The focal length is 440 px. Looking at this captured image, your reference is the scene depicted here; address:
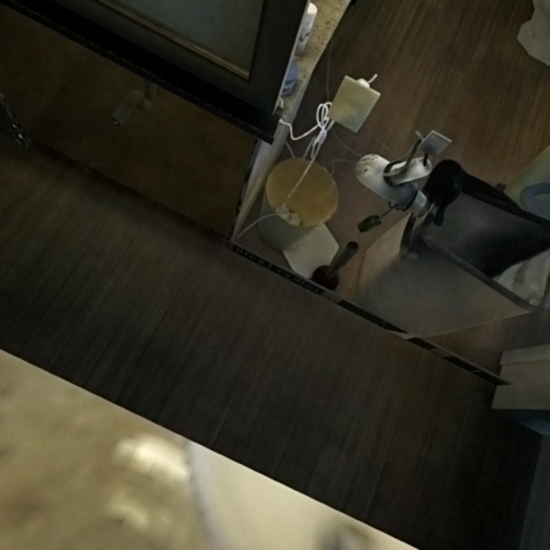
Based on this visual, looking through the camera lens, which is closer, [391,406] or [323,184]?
[323,184]

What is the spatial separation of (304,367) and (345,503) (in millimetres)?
505

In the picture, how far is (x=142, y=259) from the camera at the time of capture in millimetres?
1707

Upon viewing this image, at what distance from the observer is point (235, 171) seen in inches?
69.27

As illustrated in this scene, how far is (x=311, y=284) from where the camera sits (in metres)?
1.73

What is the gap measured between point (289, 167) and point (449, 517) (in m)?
1.44

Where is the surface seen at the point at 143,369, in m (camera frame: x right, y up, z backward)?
(-0.474, -0.340, -1.600)

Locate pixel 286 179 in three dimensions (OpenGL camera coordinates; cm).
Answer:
(4.4, 36.4, -168.2)

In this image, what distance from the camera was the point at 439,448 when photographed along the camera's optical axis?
173.6 centimetres

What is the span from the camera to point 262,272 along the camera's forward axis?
5.872 feet

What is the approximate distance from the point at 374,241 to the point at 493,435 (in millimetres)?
928

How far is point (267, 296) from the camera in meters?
1.77

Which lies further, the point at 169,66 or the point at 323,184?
the point at 323,184

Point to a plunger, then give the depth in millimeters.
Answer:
[326,278], 1761 millimeters

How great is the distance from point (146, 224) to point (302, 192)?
0.63 m

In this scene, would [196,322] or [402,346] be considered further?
[402,346]

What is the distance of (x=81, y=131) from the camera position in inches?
65.99

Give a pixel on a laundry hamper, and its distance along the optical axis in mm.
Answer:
(462, 237), 1540 mm

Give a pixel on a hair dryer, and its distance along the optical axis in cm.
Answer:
(401, 183), 99.6 cm

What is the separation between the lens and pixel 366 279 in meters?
1.72
